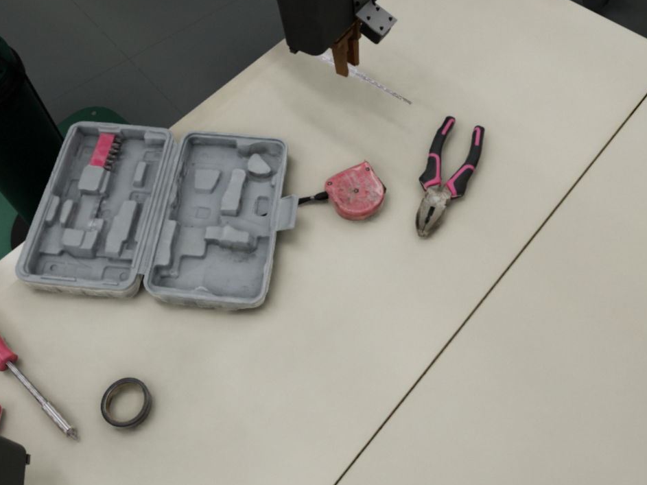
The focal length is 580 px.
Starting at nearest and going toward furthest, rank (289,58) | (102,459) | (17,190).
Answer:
(102,459), (289,58), (17,190)

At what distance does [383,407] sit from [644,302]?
0.934ft

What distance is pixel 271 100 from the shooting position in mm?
698

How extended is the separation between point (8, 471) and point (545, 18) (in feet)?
2.551

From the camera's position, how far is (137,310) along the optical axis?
0.568 m

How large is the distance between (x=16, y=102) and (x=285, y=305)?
20.73 inches

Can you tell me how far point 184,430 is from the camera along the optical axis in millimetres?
515

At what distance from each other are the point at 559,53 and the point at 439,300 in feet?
1.272

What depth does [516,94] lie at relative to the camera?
0.711 meters

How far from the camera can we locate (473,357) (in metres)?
0.553

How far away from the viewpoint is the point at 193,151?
2.138ft

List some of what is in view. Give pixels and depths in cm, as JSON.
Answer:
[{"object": "pink tape measure", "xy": [355, 202], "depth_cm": 61.0}, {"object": "grey tool case", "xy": [211, 223], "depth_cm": 60.9}, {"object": "black tape roll", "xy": [125, 425], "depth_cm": 50.4}]

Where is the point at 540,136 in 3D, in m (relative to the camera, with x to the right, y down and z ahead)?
(0.252, -0.122, 0.680)

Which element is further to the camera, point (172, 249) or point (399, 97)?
point (399, 97)

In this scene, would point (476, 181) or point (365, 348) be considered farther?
point (476, 181)

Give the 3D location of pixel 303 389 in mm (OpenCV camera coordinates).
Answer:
(-18, 135, 535)

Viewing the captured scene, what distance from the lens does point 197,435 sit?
513 mm

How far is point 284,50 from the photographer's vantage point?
29.04 inches
